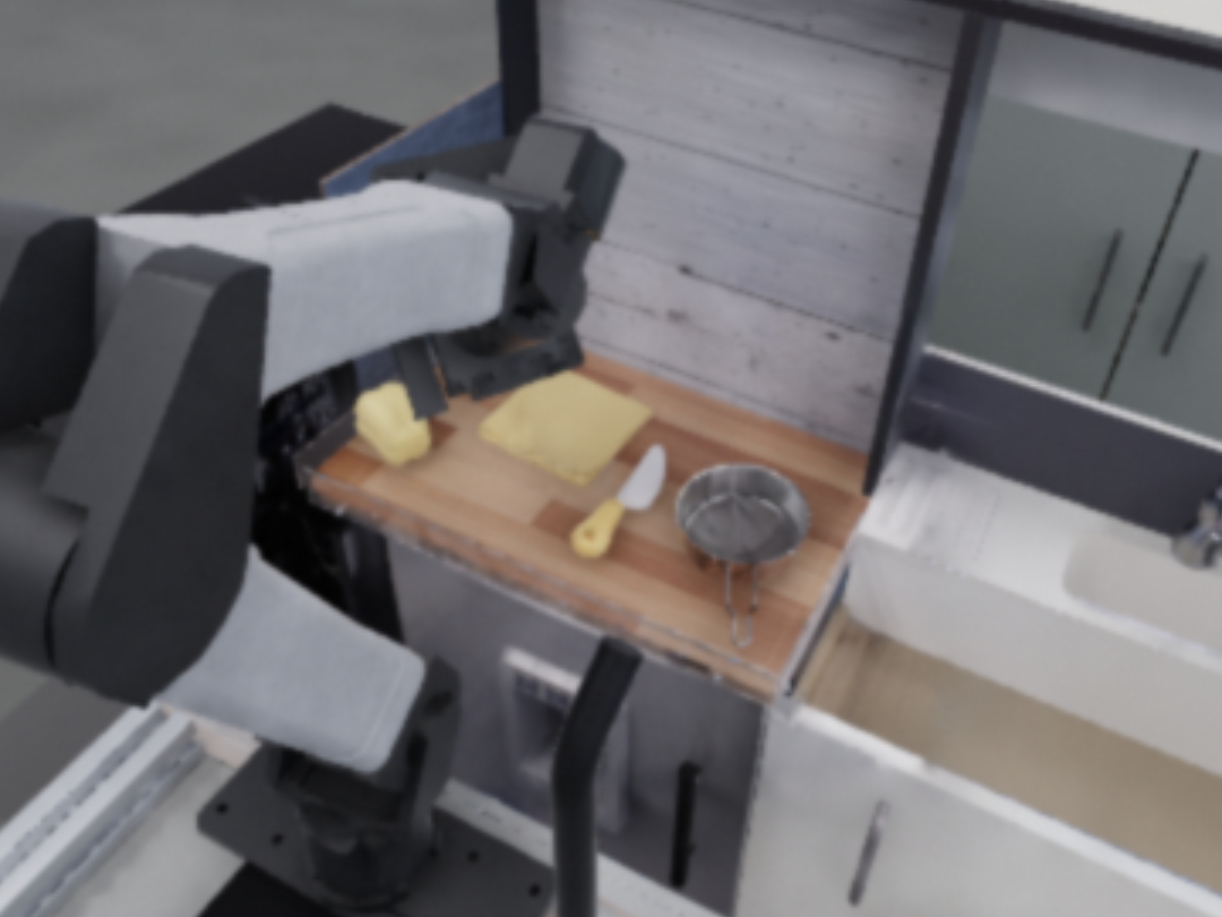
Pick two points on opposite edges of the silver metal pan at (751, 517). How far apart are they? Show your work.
True span: about 9.1 cm
Edge pixels: (703, 570), (810, 512)
Span in pixels = sqrt((810 - 703)^2 + (570 - 512)^2) = 122 px
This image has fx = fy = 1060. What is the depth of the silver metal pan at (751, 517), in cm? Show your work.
Depth = focal length * true span / span in pixels = 1060 * 9.1 / 122 = 79.1 cm
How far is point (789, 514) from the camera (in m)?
0.817
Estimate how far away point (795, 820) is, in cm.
84.1
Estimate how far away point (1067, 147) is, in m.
1.247
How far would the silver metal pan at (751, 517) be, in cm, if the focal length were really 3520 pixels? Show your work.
Depth = focal length * true span / span in pixels = 3520 * 9.1 / 122 = 262.6 cm
